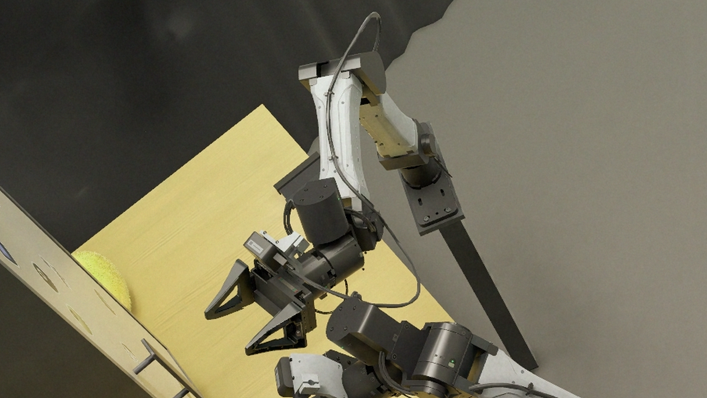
<question>For this image, determine the depth of the spot at 253,288.</question>
<answer>Roughly 171 centimeters.</answer>
<question>what depth is the spot at 150,254 at</question>
<answer>Roughly 238 centimeters.</answer>
<question>quick q: the spot at 485,207 under 500 centimeters from the cam? Write 1 for yes and 0 for no.</question>
<answer>1</answer>
<question>does the camera sit more than 600 centimeters from the spot at 705,33
Write 1 for yes and 0 for no.</question>
<answer>0</answer>
<question>Could you work out the distance between the spot at 705,33 and the spot at 485,207?</question>
<answer>Roughly 67 centimeters.</answer>
<question>Guess how far the spot at 533,259 is from the lens.</question>
<answer>Roughly 299 centimeters.</answer>
